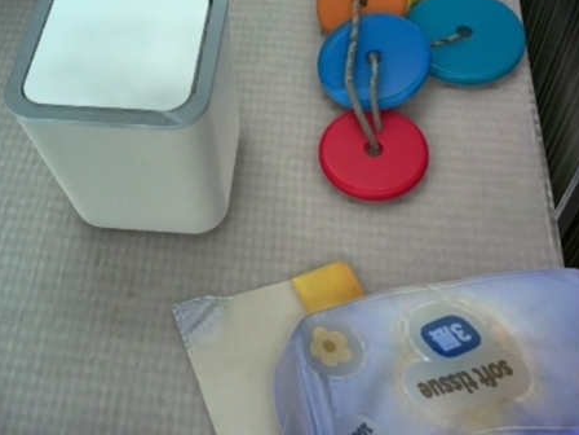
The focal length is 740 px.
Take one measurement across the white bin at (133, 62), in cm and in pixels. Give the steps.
True size ≈ 18.0 cm
Edges: (4, 95), (237, 105)
Size in pixels = sqrt((237 - 4)^2 + (105 - 95)^2) = 233 px
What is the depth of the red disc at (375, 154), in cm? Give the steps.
True size ≈ 9.5 cm
Edges: (319, 157), (428, 153)
Size in pixels = sqrt((428 - 319)^2 + (157 - 153)^2) = 109 px
Distance = focal length * true size / size in pixels = 740 * 9.5 / 109 = 64.5 cm
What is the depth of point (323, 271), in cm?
59.2
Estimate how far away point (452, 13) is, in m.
0.728
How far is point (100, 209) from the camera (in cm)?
59.0
